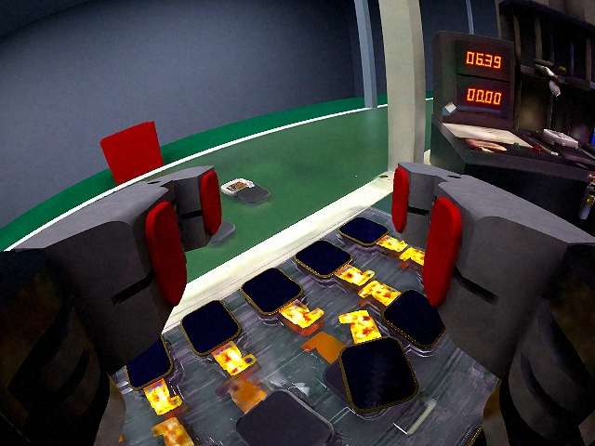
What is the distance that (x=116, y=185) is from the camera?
0.534 m

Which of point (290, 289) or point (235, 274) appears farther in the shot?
point (235, 274)

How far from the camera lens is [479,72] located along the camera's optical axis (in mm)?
221

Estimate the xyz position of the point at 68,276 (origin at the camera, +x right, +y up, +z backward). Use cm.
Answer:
(-4.8, -1.1, -3.8)

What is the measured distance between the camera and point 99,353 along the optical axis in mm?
44

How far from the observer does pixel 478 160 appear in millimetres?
178

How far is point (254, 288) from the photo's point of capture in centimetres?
17.8

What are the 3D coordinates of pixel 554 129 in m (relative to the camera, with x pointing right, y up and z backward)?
(0.398, 0.145, -0.236)

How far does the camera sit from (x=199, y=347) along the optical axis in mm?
136

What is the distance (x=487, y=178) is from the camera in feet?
0.599

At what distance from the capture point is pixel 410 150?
1.041ft

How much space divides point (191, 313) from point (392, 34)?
36.9 cm

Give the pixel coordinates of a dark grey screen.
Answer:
(271,426)

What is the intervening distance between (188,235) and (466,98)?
1.098 ft

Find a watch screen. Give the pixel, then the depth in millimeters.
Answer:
[218, 325], 151 millimeters

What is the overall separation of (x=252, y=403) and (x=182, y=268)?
0.266ft

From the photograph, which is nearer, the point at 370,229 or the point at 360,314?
the point at 360,314

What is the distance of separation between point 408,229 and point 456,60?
0.883ft

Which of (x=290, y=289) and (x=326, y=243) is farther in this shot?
(x=326, y=243)
